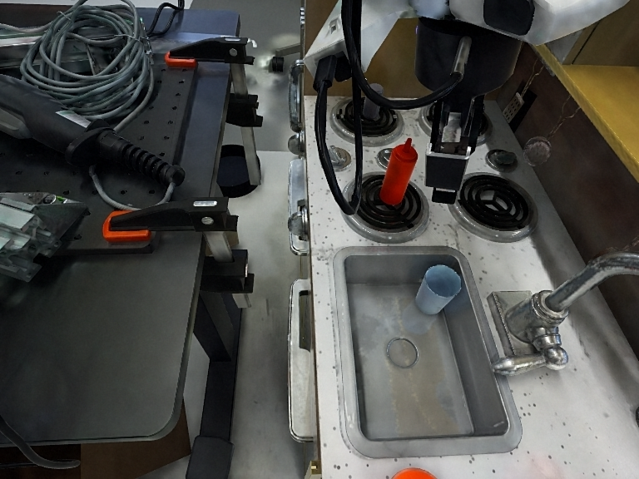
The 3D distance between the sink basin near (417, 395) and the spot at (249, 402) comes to fifty-seven centimetres.
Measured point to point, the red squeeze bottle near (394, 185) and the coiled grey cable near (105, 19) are thirty-nine centimetres apart.
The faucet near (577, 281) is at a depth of thirty-four centimetres.
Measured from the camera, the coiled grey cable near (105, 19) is forty-one centimetres away.
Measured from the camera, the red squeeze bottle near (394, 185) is fifty centimetres away.
